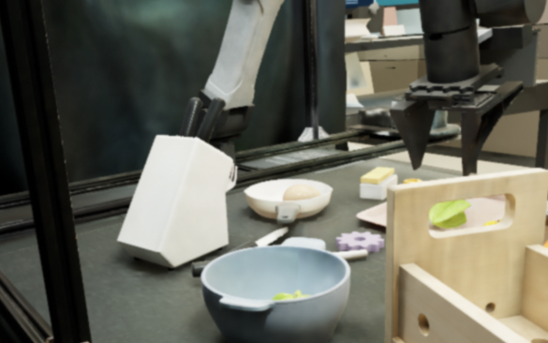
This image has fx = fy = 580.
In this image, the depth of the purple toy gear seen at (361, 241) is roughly 660 mm.
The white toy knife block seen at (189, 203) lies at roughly 623 mm from the camera.
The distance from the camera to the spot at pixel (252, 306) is 395 mm.
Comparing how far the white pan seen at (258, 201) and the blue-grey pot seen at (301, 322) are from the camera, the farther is the white pan.
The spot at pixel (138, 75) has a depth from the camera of 1088 mm.
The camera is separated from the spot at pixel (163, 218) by 608 mm.
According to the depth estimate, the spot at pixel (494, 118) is 677 mm from the camera.
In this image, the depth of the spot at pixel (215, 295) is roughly 430 mm.
